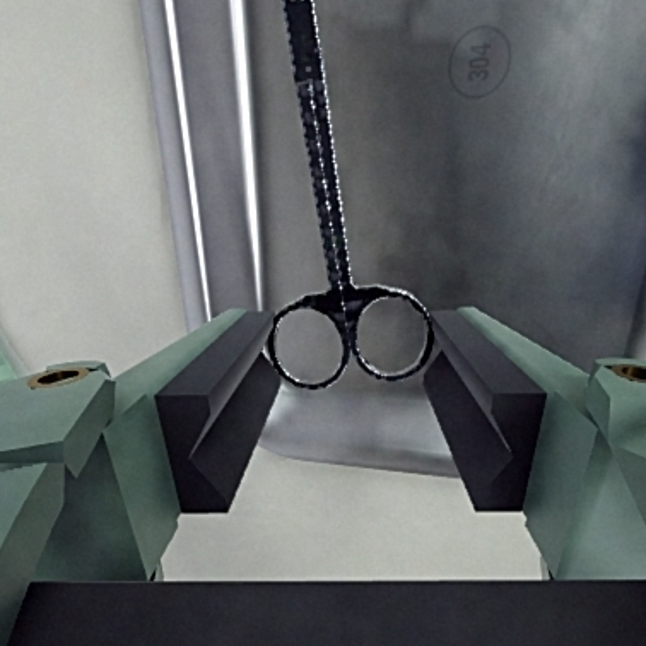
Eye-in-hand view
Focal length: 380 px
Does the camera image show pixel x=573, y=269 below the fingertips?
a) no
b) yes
a) no

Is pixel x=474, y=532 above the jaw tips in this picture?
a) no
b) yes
a) no

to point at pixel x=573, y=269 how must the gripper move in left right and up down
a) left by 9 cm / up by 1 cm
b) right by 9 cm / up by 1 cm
b) right by 9 cm / up by 1 cm

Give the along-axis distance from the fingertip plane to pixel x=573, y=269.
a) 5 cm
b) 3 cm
a) 5 cm

